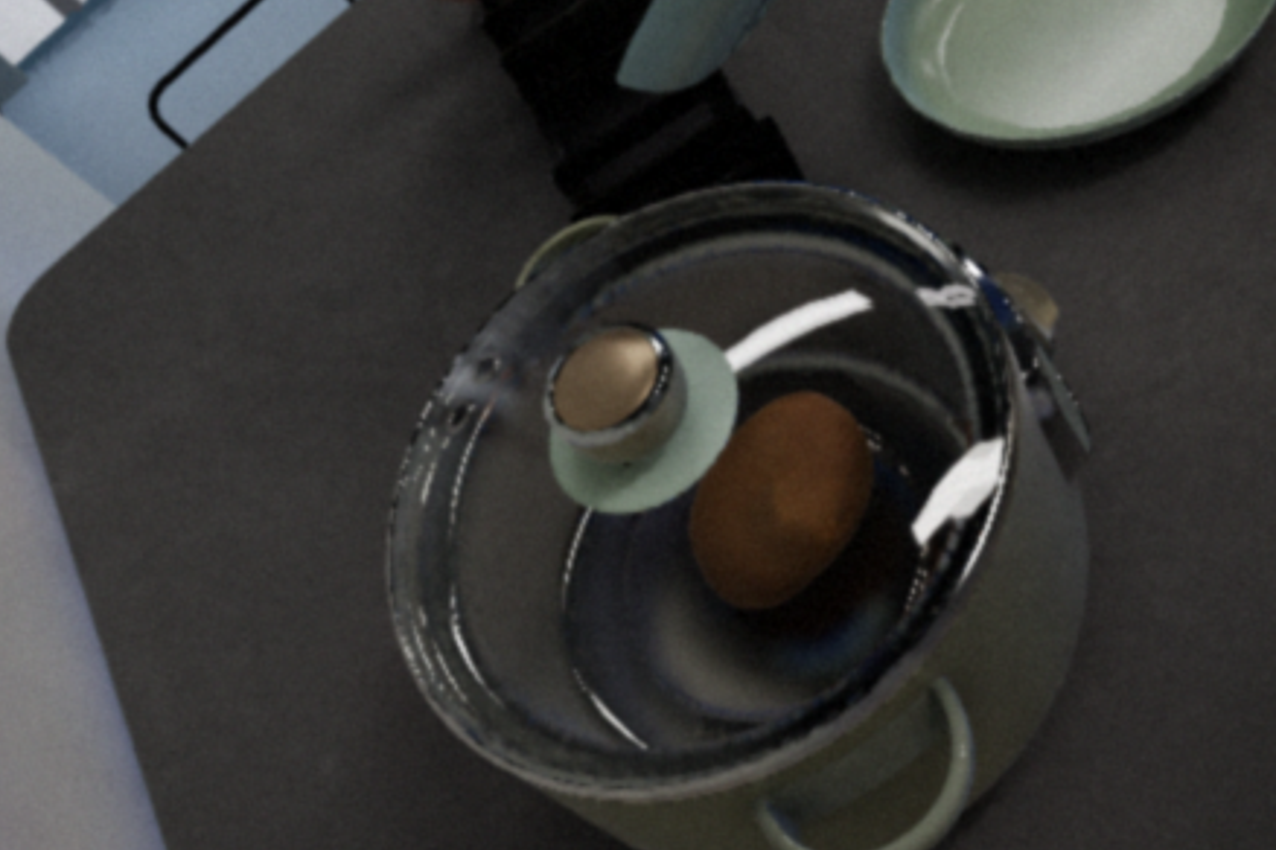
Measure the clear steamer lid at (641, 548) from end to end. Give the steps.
Physical size ≈ 23.2 cm
Edge pixels: (457, 733), (946, 244)
Apparent size = √((946 − 457)² + (733 − 244)²) = 692 px
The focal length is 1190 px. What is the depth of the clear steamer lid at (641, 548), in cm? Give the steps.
Depth = focal length × physical size ÷ apparent size = 1190 × 23.2 ÷ 692 = 39.9 cm
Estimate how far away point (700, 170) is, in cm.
57.7
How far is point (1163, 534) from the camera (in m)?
0.472
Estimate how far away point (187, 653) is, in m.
0.674
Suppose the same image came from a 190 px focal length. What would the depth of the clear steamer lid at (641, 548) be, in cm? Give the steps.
Depth = focal length × physical size ÷ apparent size = 190 × 23.2 ÷ 692 = 6.4 cm
